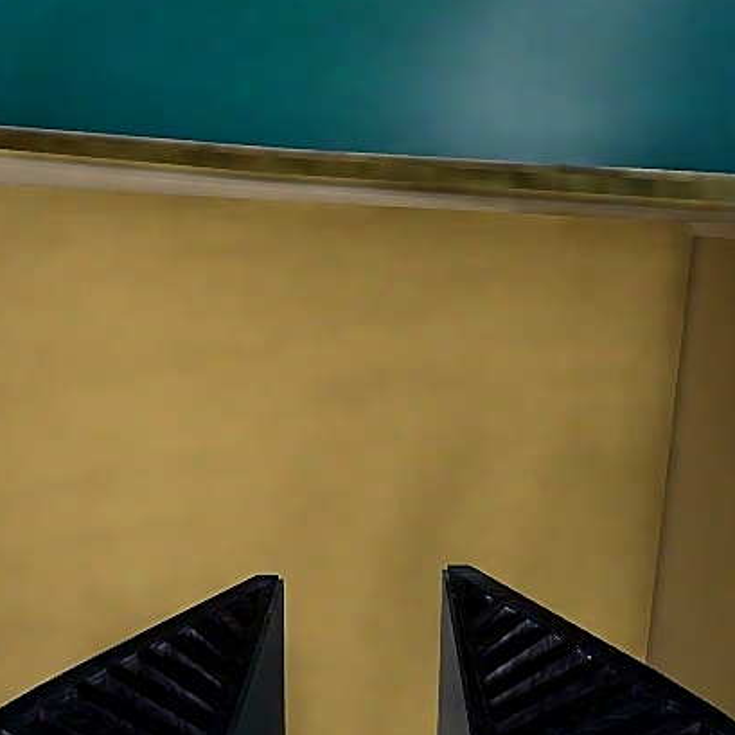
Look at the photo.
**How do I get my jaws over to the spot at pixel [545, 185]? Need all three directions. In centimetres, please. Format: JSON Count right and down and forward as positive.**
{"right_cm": 2.1, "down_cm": -5.6, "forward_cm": 0.8}

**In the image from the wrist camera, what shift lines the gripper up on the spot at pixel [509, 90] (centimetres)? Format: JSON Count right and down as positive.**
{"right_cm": 3.7, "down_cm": -8.6}

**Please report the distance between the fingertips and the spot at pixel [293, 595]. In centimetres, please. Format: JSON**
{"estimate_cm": 18.4}

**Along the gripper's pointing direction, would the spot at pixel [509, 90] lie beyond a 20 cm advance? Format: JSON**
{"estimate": false}

